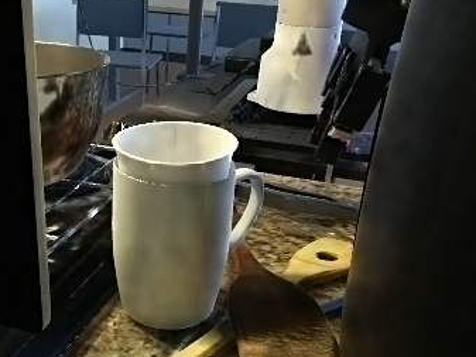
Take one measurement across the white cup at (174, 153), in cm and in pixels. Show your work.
Physical span ≈ 7.9 cm
Edge pixels: (116, 150), (231, 156)
Span in the image = √((231 − 116)² + (156 − 150)²) = 115 px
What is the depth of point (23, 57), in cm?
16.5
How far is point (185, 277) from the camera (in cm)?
44.1
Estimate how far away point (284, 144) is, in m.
1.01
